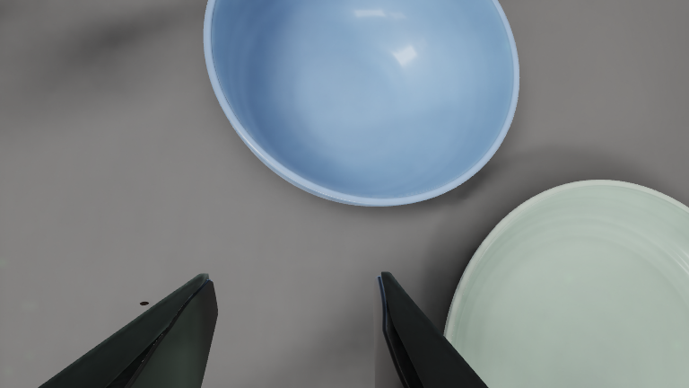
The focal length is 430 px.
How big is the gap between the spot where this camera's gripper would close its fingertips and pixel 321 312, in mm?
127

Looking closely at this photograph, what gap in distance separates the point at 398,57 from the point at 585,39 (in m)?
0.137

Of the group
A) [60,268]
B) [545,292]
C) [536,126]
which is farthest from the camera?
[536,126]

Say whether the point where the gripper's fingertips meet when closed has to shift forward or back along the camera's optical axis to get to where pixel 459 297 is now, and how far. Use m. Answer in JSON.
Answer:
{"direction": "forward", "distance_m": 0.107}

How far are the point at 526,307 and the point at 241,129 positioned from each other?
6.65 inches

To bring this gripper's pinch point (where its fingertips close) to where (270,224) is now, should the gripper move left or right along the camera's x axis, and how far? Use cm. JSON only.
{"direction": "left", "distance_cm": 2.7}

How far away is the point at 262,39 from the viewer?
0.210 metres

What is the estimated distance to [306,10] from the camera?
221 mm

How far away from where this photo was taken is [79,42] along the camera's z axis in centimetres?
20.9

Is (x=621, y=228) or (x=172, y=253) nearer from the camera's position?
(x=172, y=253)

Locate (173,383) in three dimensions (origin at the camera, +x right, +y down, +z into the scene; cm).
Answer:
(-2.5, 2.8, 6.3)

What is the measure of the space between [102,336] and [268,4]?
0.168 m

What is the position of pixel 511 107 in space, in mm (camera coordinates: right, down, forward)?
(72, -37, 184)

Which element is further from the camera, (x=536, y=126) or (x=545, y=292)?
(x=536, y=126)

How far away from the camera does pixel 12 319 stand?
0.583 feet

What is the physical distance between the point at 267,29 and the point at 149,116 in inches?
2.82

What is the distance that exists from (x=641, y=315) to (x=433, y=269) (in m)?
0.121

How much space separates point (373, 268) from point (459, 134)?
0.259 ft

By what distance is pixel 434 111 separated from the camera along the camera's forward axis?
22.6cm

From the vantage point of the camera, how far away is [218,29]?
174mm

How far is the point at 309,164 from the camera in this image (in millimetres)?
207

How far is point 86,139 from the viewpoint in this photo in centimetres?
20.0

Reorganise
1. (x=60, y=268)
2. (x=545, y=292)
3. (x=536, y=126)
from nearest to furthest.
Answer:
(x=60, y=268) < (x=545, y=292) < (x=536, y=126)

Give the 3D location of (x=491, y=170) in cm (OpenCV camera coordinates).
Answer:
(8.3, -1.3, 24.2)

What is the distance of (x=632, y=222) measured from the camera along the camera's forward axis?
0.242 meters

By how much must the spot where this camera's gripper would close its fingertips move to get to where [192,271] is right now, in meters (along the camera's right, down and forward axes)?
(-0.061, 0.015, 0.113)

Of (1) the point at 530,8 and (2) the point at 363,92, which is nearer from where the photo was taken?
(2) the point at 363,92
